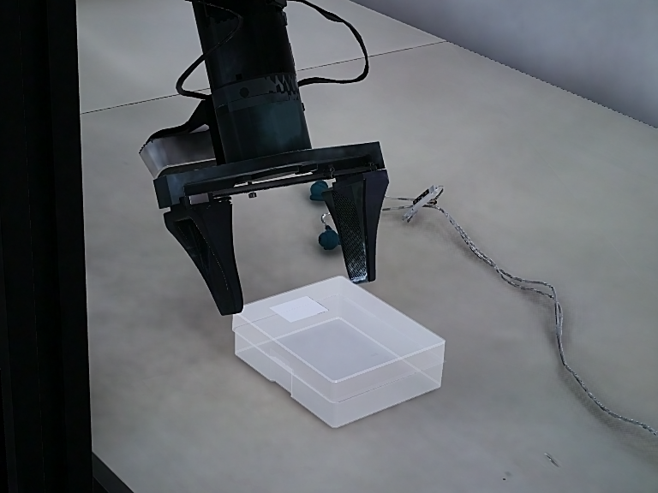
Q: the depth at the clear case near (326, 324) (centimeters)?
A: 88.9 cm
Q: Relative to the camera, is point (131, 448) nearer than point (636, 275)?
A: yes
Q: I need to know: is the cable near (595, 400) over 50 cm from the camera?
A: yes
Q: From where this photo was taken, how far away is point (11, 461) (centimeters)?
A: 51.2 cm
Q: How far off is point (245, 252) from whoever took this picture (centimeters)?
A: 105.4 cm
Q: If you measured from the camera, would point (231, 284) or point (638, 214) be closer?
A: point (231, 284)
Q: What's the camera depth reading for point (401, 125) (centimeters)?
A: 130.7 cm
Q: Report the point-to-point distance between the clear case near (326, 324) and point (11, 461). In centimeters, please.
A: 39.5 cm
